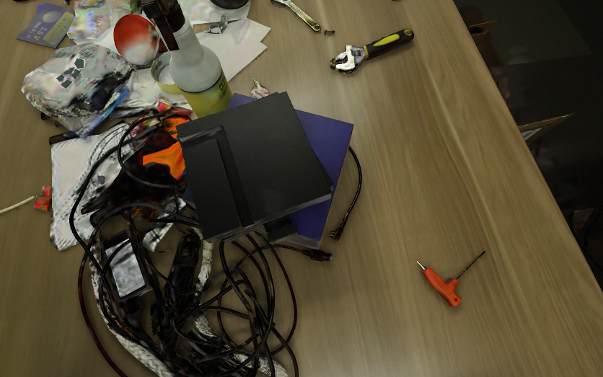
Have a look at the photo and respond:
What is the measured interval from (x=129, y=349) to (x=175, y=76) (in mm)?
353

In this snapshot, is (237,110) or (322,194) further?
(237,110)

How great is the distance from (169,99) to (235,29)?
200mm

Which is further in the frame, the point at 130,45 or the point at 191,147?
the point at 130,45

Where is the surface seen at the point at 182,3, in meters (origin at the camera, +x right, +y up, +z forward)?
(-0.255, 0.395, 0.600)

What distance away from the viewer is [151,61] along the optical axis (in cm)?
54.4

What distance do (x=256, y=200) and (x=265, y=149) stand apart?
0.064m

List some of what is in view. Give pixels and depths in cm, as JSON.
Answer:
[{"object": "adjustable wrench", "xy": [387, 43], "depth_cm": 52.8}]

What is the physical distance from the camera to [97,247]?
16.04 inches

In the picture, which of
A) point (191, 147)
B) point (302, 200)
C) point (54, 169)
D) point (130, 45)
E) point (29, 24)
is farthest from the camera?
point (29, 24)

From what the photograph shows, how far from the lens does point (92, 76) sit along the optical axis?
0.507 meters

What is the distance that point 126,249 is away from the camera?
38.7 centimetres

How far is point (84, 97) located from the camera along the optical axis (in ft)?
1.585

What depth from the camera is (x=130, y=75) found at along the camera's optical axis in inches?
20.50

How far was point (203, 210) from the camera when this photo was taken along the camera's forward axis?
1.020ft

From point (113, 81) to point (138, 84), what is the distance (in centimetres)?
3.7

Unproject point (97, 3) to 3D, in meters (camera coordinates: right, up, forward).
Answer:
(-0.430, 0.389, 0.597)

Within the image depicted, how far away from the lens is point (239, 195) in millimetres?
324
